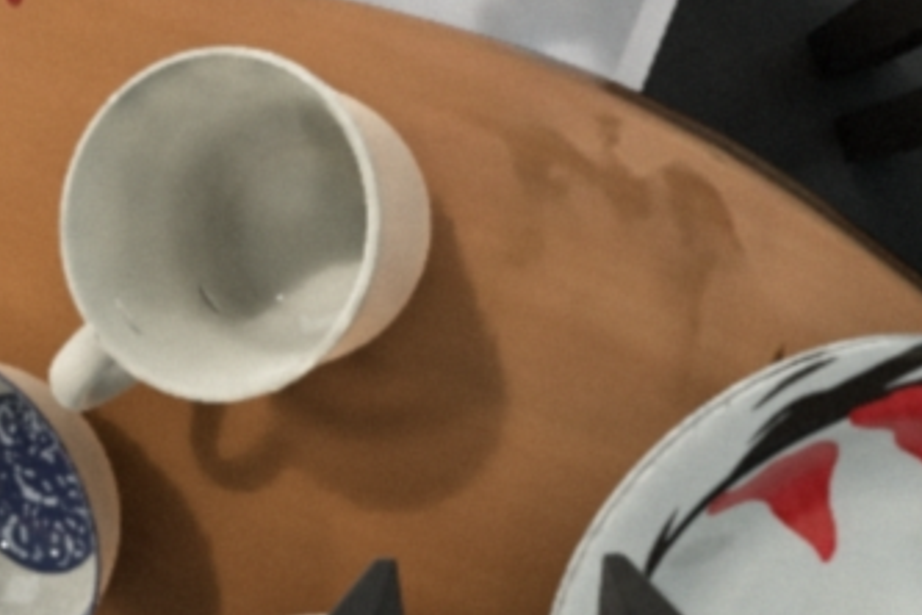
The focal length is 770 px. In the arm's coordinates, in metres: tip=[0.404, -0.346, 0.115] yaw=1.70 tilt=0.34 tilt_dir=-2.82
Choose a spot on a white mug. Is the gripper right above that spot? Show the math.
White mug: pixel (256, 195)
Going straight down, the gripper lands at: (522, 382)
Offset right in the image: about -0.088 m
Offset up in the image: about 0.067 m
Image right, in the arm's axes = (cos(yaw), sin(yaw)) = (cos(1.70), sin(1.70)) = (-0.129, 0.992)
Image up, in the arm's axes = (-sin(yaw), cos(yaw)) = (-0.992, -0.129)
Move = offset right * image right + offset up * image up = -0.088 * (-0.129, 0.992) + 0.067 * (-0.992, -0.129) = (-0.055, -0.096) m
New position = tip + move = (0.404, -0.346) + (-0.055, -0.096) = (0.349, -0.442) m
Distance to move = sqrt((-0.055)^2 + (-0.096)^2) = 0.111 m
Lined up (within 0.02 m)? 0.111 >= 0.02, so no
